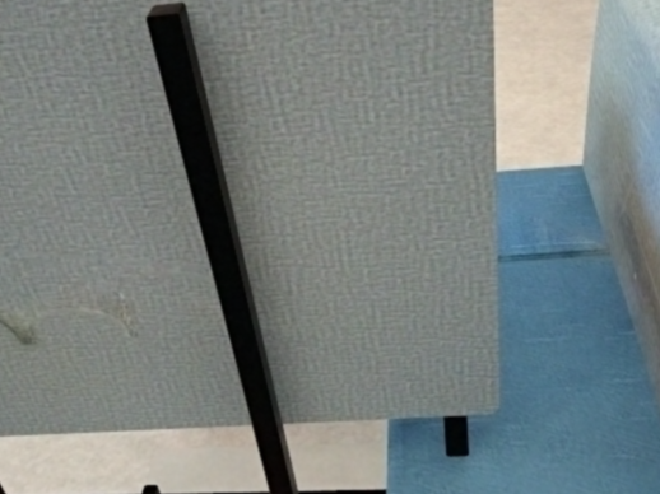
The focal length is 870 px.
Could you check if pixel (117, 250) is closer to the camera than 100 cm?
yes

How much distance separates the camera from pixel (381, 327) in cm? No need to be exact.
roughly 70 cm

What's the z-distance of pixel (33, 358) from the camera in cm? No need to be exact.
roughly 74 cm

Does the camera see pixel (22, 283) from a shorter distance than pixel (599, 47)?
yes

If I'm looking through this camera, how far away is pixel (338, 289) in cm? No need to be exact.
roughly 68 cm

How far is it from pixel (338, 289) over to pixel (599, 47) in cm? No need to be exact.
roughly 59 cm

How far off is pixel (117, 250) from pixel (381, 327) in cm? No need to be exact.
roughly 22 cm

